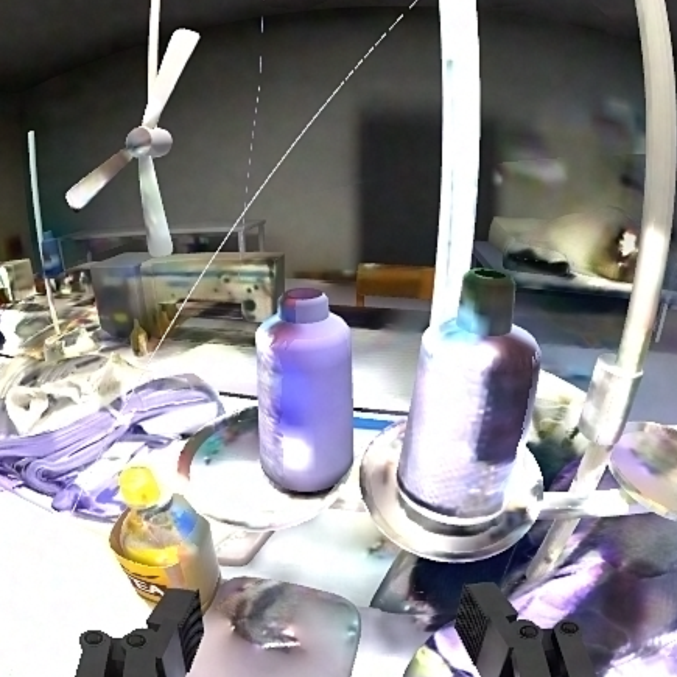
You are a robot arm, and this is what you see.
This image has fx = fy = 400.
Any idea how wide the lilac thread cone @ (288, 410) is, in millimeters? 54 millimeters.
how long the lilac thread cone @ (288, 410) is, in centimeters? 12.1 centimeters.
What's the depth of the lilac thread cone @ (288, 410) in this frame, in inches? 8.4 inches.
